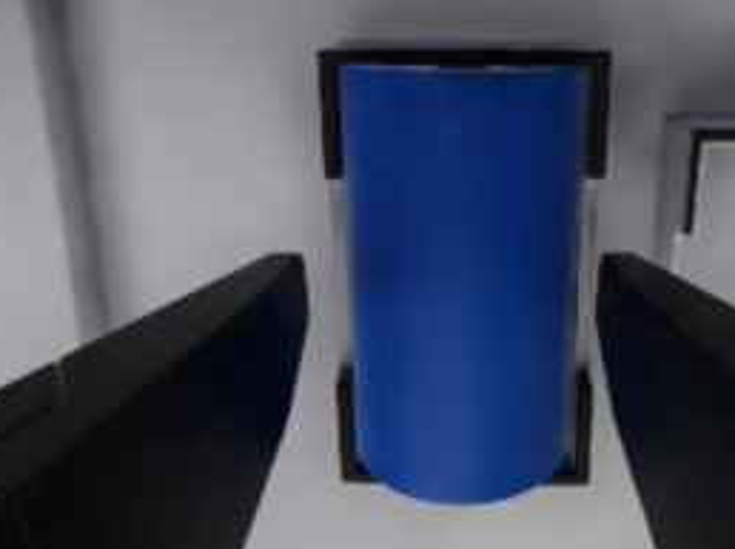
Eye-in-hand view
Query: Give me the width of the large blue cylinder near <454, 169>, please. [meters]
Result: The width of the large blue cylinder near <454, 169> is 0.030 meters.
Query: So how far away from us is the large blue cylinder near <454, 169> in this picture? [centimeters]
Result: Along the camera's viewing axis, the large blue cylinder near <454, 169> is 7.8 centimeters out.
